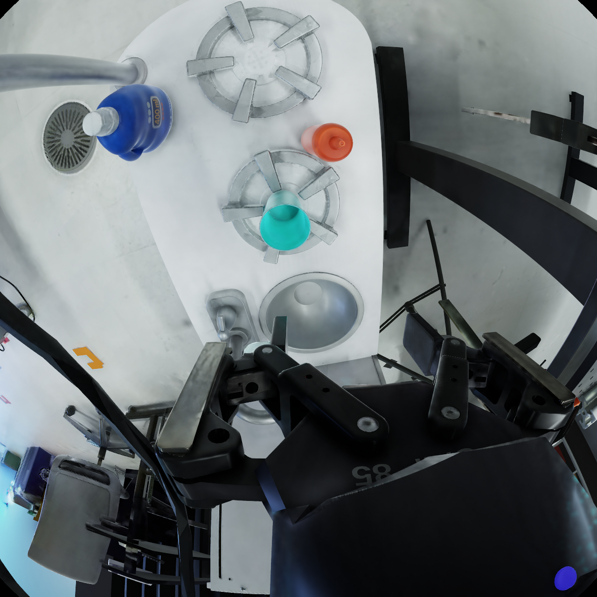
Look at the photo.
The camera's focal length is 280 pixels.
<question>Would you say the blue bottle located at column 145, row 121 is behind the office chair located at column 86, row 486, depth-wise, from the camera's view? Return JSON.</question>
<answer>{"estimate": false}</answer>
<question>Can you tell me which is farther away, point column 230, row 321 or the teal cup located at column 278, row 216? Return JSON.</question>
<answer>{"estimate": "point column 230, row 321"}</answer>
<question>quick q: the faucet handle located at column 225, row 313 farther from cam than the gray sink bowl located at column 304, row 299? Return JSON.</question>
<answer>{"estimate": false}</answer>
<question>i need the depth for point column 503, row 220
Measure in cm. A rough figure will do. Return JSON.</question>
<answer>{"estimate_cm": 32}</answer>
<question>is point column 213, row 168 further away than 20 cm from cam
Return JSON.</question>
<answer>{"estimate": true}</answer>
